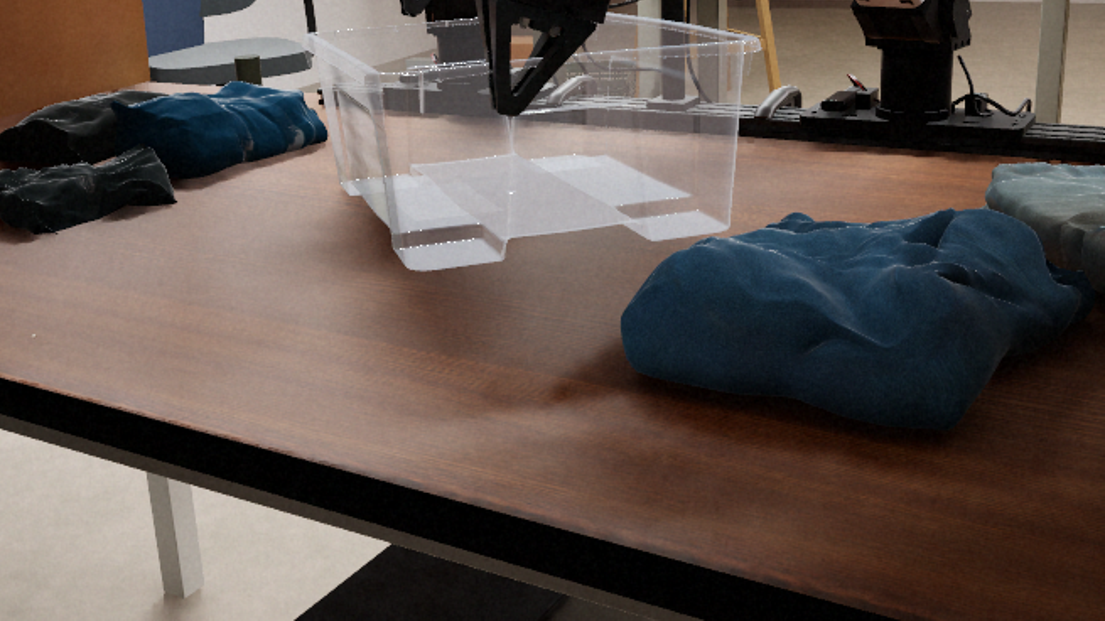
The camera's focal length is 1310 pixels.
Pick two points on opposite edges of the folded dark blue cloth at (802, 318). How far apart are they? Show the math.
Actual span ≈ 26.1 cm
Edges: (621, 318), (1084, 318)
Apparent span = 1084 − 621 = 463 px
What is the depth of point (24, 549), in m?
2.092
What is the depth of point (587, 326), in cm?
82.5
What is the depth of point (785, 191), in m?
1.093
